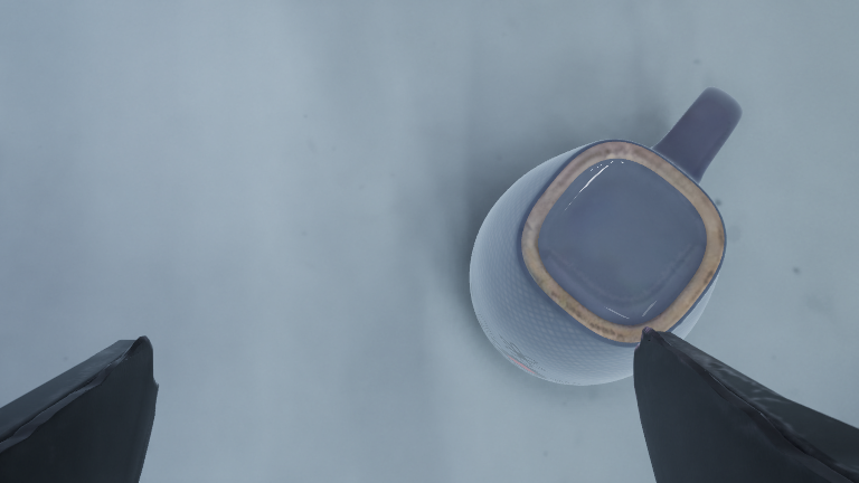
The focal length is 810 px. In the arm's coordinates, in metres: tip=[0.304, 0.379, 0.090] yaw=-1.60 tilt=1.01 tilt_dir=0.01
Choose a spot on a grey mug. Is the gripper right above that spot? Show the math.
Grey mug: at (597, 207)
Spot straight below the gripper: (430, 345)
Error right in the image ≈ 0.043 m
Error up in the image ≈ 0.029 m
Image right, in the arm's axes = (cos(yaw), sin(yaw)) = (cos(-1.60), sin(-1.60)) = (-0.029, -1.000)
Image up, in the arm's axes = (-sin(yaw), cos(yaw)) = (1.000, -0.029)
Move = error right × image right + error up × image up = 0.043 × (-0.029, -1.000) + 0.029 × (1.000, -0.029) = (0.028, -0.044) m
Target = tip + move = (0.304, 0.379) + (0.028, -0.044) = (0.332, 0.335) m
Distance to move = √(0.028² + (-0.044)²) = 0.052 m
Lined up (within 0.02 m)? 0.052 ≥ 0.02, so no
